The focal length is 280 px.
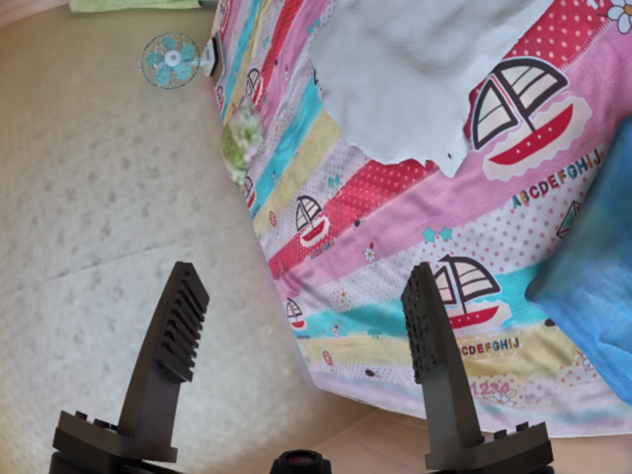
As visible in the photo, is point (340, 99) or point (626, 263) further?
point (340, 99)

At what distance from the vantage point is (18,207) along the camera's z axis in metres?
0.855

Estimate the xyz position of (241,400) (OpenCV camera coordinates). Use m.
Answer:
(-0.340, 0.745, 1.112)

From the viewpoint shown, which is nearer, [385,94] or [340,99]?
[385,94]

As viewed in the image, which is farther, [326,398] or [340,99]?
[326,398]

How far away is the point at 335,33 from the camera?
20.40 inches

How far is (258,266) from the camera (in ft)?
4.391

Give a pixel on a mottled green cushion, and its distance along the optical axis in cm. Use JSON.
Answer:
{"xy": [240, 134], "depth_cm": 110.8}

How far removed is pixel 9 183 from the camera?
842 mm

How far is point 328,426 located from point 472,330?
3.763ft

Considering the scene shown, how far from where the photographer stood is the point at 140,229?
1143mm

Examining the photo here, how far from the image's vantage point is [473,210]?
40.9cm

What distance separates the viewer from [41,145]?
0.972 meters

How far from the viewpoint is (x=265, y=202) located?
3.767ft

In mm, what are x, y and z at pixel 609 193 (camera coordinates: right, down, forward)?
(323, -48, 188)

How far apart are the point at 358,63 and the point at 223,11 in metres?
1.113

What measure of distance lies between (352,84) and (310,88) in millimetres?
195

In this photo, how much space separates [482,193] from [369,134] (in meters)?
0.249
